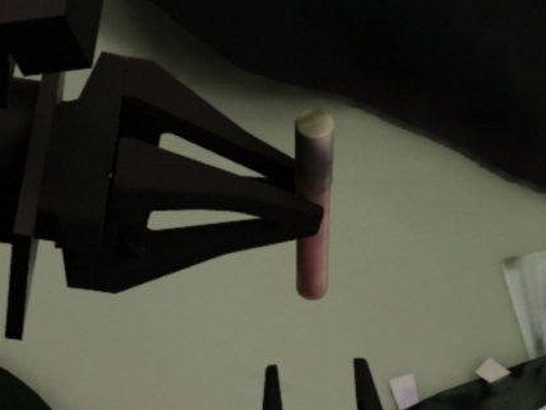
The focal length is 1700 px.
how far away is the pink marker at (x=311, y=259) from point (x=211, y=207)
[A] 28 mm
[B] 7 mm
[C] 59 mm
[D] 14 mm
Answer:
[C]
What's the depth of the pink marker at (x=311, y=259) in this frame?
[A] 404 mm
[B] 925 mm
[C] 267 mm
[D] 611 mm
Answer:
[D]
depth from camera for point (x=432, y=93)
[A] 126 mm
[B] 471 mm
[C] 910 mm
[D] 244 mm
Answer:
[C]
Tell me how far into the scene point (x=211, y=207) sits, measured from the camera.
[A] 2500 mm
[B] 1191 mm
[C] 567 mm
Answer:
[C]
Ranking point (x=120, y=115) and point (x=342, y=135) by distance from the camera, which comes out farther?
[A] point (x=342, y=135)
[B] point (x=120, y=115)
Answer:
[A]
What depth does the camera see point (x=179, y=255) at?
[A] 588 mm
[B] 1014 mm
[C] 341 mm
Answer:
[A]
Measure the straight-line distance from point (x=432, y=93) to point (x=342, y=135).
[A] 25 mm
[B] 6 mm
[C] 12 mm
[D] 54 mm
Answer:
[D]
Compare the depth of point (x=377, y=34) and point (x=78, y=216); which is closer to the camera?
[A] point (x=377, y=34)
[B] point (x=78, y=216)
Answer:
[B]
